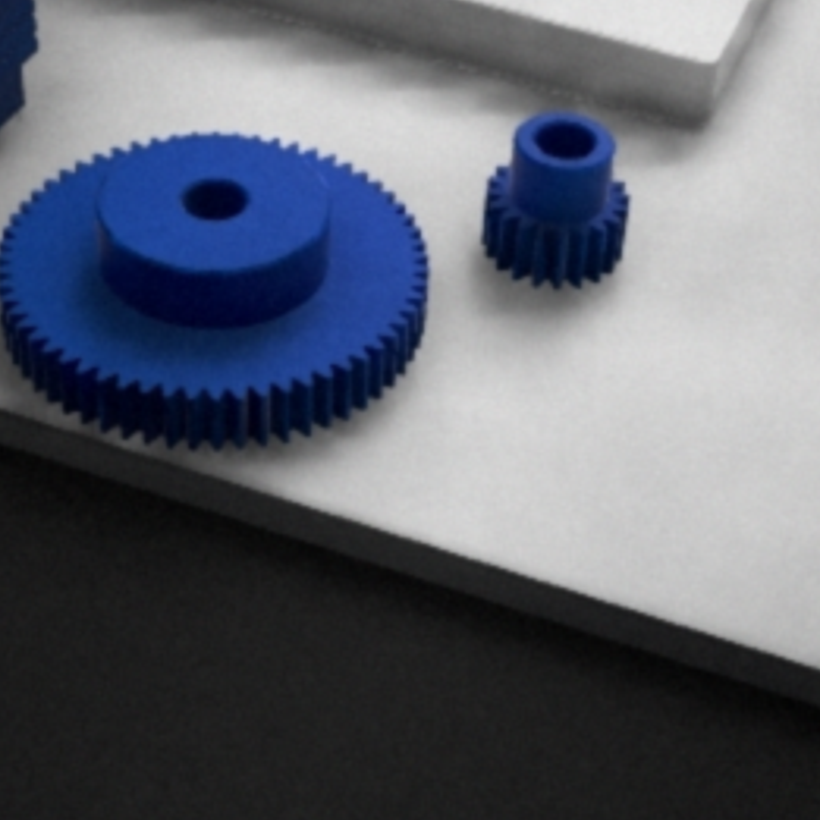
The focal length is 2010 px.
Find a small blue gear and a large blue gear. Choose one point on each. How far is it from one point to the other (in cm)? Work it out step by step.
Small blue gear: pixel (554, 177), depth ~ 30.3 cm
Large blue gear: pixel (186, 309), depth ~ 28.0 cm
Offset across the image ~ 5.5 cm
Depth offset = 30.3 - 28.0 = 2.3 cm
Straight-line distance = sqrt(offset across the image**2 + depth offset**2) = sqrt(5.5**2 + 2.3**2) = 6.0 cm
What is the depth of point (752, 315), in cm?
31.3
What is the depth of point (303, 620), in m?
0.267
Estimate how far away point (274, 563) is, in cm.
27.4
